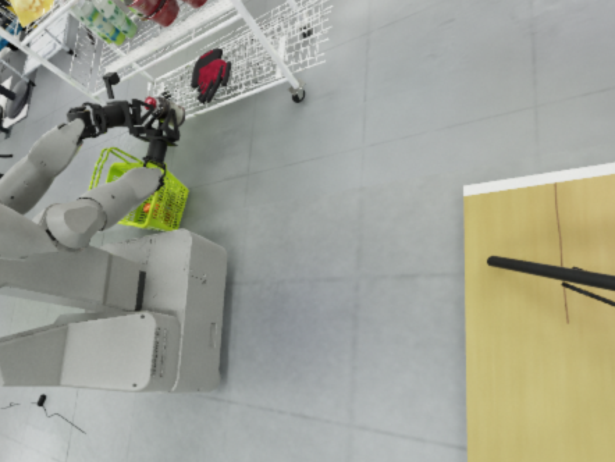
Give me the range from the camera to the clear green bottle at pixel x=120, y=21.
a) 1.283m
b) 1.844m
a) 1.283m
How far apart, point to point, are the clear green bottle at pixel x=120, y=21 and the point at x=57, y=102?
a) 2.989m
b) 1.444m
c) 6.189m
b) 1.444m
Which of the point at x=285, y=144 and the point at x=52, y=159 is the camera farther from?
a) the point at x=52, y=159
b) the point at x=285, y=144
b) the point at x=285, y=144
